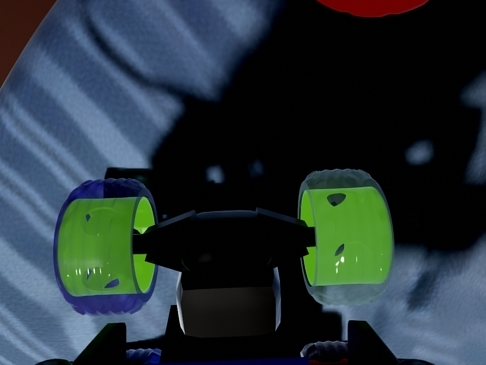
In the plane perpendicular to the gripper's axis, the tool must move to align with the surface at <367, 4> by 6 centimetres right and 14 centimetres up.
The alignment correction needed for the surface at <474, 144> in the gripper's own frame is 13 centimetres right and 8 centimetres up.
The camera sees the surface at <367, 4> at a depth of 17 centimetres.
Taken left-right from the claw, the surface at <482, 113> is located 13 centimetres right.
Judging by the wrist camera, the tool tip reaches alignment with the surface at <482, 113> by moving up.
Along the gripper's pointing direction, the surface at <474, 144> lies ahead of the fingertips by 4 centimetres.
